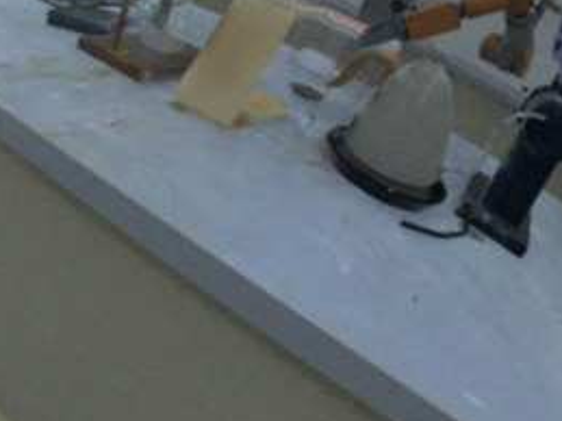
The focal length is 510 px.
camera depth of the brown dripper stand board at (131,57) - 734 mm
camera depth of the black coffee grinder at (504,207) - 744 mm
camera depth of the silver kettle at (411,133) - 640 mm
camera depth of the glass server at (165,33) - 787 mm
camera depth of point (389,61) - 684 mm
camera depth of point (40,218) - 682 mm
